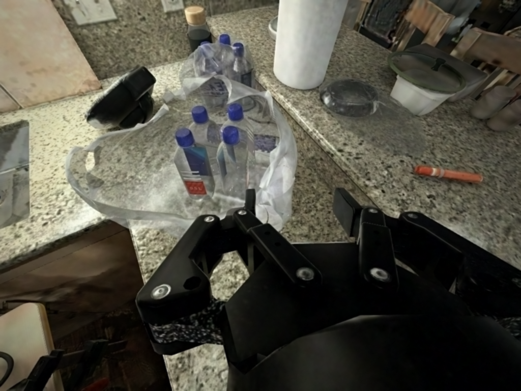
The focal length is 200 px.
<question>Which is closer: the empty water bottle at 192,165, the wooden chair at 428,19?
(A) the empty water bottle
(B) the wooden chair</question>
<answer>A</answer>
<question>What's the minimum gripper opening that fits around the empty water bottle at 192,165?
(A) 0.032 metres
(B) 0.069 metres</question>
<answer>B</answer>
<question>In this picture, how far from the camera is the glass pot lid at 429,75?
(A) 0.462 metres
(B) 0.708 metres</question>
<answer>A</answer>
